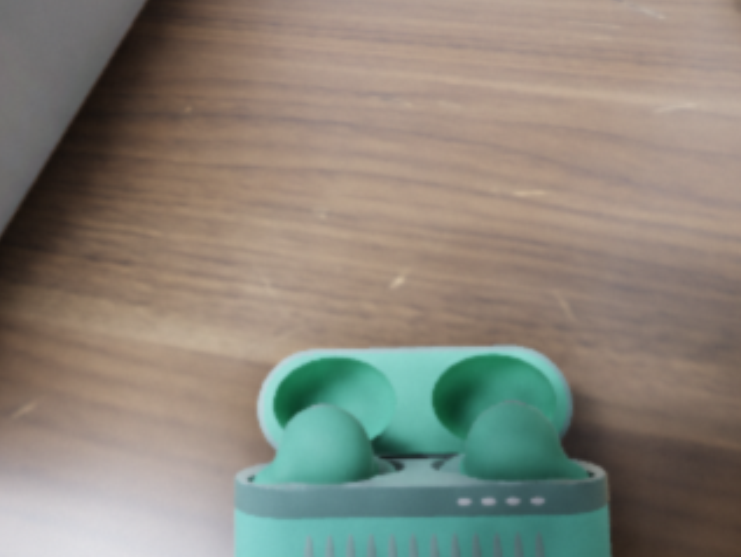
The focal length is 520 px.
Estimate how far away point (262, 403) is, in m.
0.100
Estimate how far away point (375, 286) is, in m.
0.129
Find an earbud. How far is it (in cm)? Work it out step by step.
Position in the image: (342, 438)
Opposite edges: (324, 404), (324, 483)
Apparent size = 483 - 404 = 79 px
Real size ≈ 1.2 cm
Depth = focal length · real size / apparent size = 520 · 1.2 / 79 = 7.9 cm
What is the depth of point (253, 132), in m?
0.160
